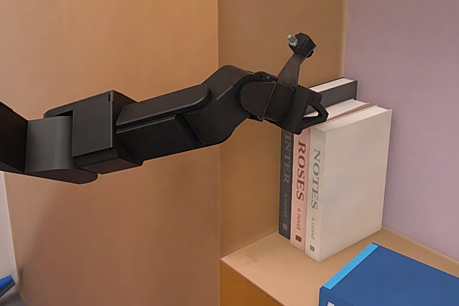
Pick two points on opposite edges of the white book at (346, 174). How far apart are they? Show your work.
Actual span ≈ 24.1 cm
Edges: (339, 251), (352, 113)
Span in the image = √((352 − 339)² + (251 − 113)²) = 139 px
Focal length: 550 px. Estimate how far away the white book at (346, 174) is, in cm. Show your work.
Distance from the camera = focal length × actual span / span in the image = 550 × 24.1 / 139 = 95.4 cm
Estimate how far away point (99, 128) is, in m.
0.800
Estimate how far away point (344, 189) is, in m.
0.910
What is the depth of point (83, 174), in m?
0.854
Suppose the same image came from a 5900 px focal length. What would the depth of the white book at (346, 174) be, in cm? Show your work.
Distance from the camera = focal length × actual span / span in the image = 5900 × 24.1 / 139 = 1022.9 cm
